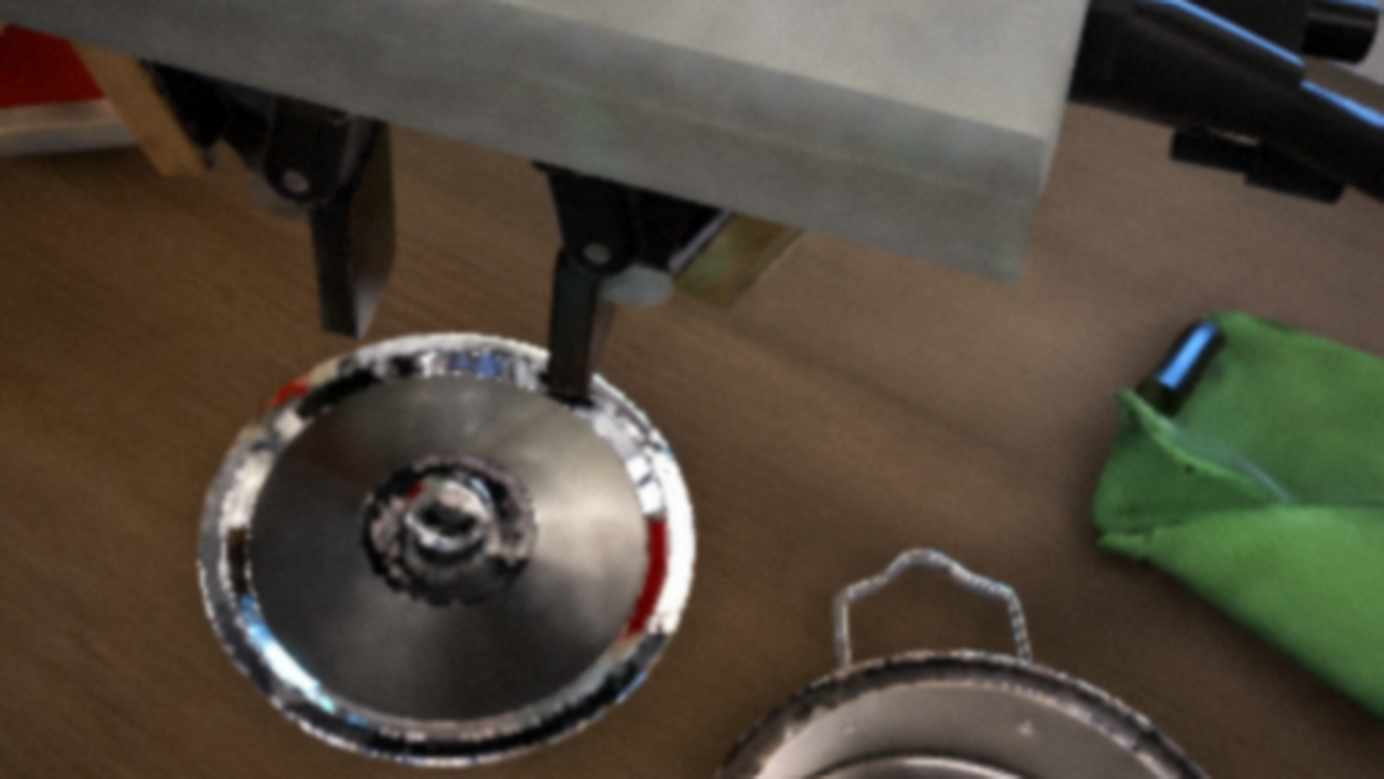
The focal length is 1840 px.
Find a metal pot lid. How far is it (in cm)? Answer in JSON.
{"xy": [369, 545], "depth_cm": 36.3}
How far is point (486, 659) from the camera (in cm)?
35.3
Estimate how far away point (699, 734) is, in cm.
34.8
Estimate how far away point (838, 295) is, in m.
0.41
